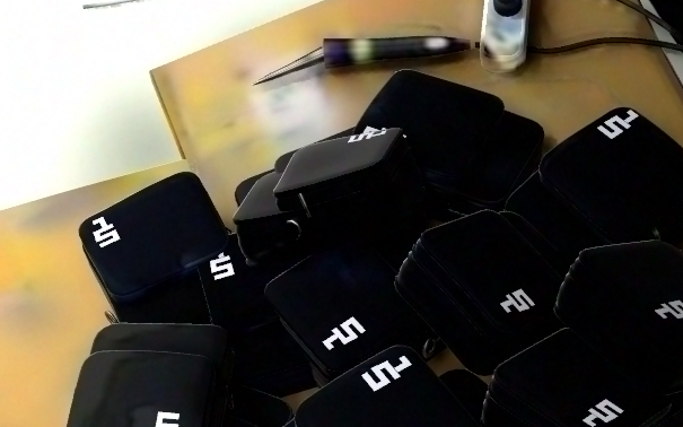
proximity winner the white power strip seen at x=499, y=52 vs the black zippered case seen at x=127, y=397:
the black zippered case
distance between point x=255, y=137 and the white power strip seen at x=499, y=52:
0.28 metres
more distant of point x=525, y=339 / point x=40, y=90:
point x=40, y=90
